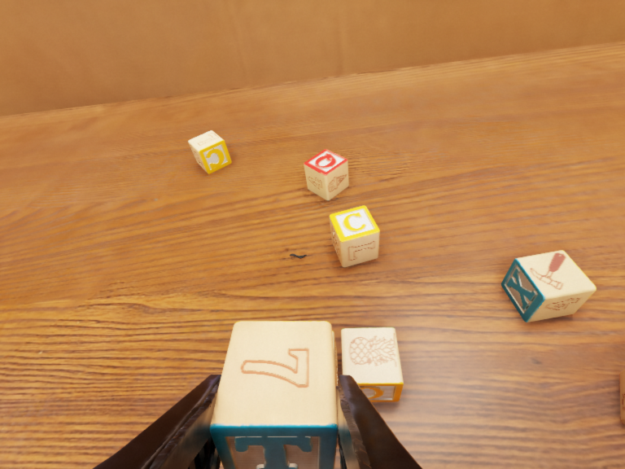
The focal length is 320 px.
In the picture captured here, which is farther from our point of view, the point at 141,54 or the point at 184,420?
the point at 141,54

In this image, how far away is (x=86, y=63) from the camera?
49.5cm

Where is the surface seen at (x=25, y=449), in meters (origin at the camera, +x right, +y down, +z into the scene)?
(-0.163, 0.122, 0.184)

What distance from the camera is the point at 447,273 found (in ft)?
0.757

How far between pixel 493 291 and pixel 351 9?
0.405m

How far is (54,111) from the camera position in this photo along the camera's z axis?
20.59 inches

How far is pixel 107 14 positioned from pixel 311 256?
1.523 feet

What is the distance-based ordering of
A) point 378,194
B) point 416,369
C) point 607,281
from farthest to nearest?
point 378,194
point 607,281
point 416,369

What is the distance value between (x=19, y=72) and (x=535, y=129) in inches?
28.95

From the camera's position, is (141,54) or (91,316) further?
(141,54)

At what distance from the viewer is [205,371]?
202mm

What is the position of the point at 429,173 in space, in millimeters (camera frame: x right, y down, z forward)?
(111, -59, 309)

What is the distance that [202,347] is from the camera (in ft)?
0.702

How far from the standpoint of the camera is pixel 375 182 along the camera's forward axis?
1.010 feet

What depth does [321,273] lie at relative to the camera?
243 millimetres

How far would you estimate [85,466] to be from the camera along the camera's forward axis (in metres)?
0.175

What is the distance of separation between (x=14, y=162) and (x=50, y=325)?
30.9 centimetres

